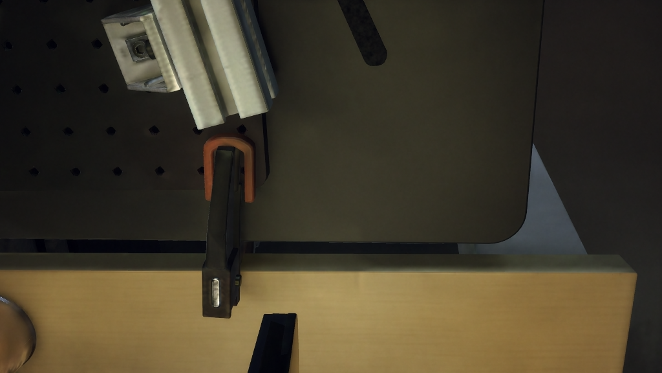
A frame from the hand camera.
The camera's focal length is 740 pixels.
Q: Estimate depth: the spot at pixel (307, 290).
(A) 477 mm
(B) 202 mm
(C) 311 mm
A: A
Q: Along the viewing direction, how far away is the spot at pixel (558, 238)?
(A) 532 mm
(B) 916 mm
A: A
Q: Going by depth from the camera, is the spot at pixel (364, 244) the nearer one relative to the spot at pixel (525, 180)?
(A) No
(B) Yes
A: A
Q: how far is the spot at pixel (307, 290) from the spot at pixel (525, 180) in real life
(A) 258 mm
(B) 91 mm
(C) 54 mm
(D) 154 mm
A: D
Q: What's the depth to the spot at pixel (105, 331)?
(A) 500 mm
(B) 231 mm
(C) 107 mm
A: A
